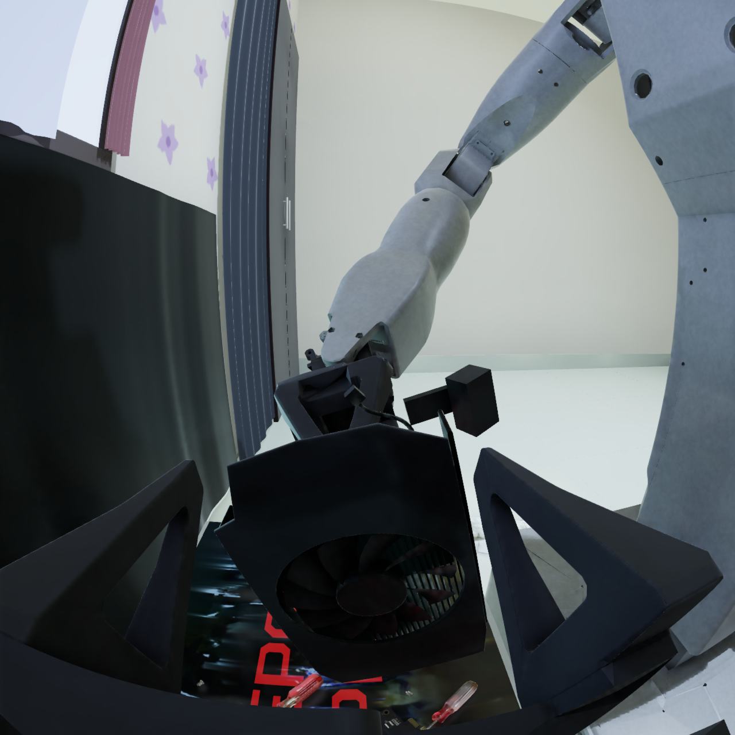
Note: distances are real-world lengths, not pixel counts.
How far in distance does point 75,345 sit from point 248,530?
38.8cm

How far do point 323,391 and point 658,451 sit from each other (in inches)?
13.36

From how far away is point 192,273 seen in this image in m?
0.725

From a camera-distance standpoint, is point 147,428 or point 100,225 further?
point 147,428

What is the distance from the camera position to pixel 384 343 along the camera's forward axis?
1.362ft

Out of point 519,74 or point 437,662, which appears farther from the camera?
point 519,74

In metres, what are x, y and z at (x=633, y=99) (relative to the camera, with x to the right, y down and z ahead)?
(0.233, -0.236, 0.216)

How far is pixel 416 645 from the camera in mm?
163

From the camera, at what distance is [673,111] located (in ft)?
0.581

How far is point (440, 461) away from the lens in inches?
4.89

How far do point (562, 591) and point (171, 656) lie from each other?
0.474 meters

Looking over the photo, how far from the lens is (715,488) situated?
0.217 m

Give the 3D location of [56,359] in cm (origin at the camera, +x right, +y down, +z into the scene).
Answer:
(-34.3, -0.9, 32.1)

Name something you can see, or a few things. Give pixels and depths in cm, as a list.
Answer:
- red handled screwdriver [301,695]: 25.9 cm
- clear handled screwdriver [454,706]: 24.4 cm
- black computer cooler [382,530]: 13.2 cm

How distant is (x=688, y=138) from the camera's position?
18.3cm

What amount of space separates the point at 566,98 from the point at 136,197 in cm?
68.0

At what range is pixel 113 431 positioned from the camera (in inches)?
17.01

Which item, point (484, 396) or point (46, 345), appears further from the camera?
point (46, 345)
